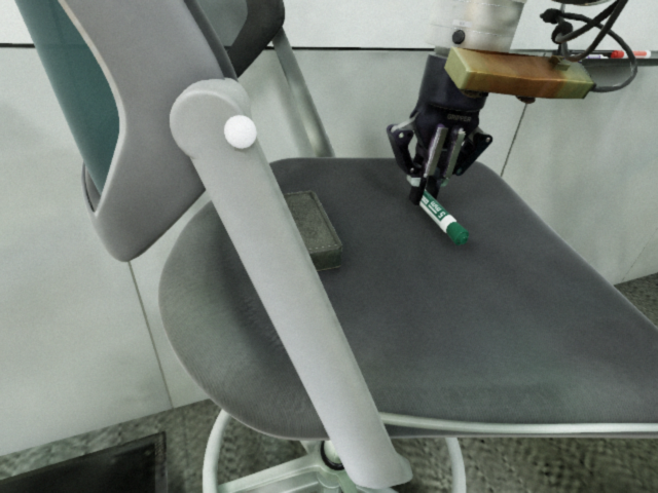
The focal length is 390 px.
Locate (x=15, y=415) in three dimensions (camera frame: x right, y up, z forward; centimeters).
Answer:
(-72.1, -38.9, 88.9)

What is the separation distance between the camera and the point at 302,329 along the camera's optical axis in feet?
0.56

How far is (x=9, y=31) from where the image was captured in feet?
1.69

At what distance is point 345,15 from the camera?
2.147 ft

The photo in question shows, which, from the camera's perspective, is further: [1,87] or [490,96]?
[490,96]

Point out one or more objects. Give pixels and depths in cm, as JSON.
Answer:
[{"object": "pen", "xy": [443, 220], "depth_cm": 44.9}]

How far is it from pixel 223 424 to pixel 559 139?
1.07m

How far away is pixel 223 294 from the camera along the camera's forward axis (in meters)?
0.38

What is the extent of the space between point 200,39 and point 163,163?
0.05 meters

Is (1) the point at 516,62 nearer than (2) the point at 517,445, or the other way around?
(1) the point at 516,62

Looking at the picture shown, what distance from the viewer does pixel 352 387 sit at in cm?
19.8

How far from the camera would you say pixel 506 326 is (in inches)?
13.68

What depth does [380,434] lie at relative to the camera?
227mm

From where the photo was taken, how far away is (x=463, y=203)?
0.55 metres

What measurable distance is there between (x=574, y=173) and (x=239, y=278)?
1115 millimetres

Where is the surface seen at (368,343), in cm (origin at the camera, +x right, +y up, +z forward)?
(3.3, -8.2, 32.5)

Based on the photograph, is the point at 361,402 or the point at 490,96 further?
the point at 490,96

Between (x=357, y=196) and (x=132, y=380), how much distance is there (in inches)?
30.74
